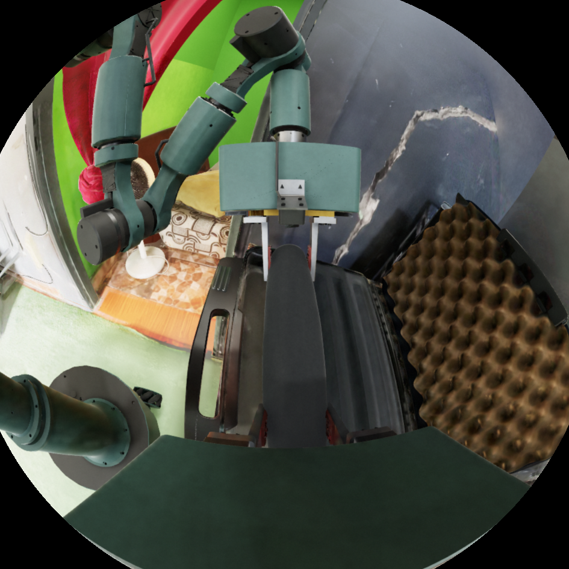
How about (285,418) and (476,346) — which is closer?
(285,418)

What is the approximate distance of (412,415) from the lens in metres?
0.253

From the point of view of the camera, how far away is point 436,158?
32.2 cm

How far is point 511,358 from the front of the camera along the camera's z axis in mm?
143

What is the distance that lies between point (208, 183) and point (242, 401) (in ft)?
4.584

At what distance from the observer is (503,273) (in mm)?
180

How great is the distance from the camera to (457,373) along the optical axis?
0.686ft

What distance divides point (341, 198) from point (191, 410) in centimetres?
26.7

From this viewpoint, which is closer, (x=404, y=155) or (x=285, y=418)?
(x=285, y=418)

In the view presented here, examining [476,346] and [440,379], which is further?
[440,379]

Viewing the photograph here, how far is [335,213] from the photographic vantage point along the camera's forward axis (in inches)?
9.57

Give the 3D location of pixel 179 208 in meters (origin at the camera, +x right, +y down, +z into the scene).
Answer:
(-0.647, -0.475, 1.185)

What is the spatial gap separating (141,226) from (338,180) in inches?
9.38

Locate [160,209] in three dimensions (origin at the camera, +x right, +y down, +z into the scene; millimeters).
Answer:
(-169, -105, 253)

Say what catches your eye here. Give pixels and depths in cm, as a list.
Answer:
- white round-based stand (138,265): 115.5 cm
- black foam microphone (305,366): 15.6 cm

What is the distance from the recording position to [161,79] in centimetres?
77.8

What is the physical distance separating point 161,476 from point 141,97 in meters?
0.335

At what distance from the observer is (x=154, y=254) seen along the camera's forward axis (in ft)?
4.101
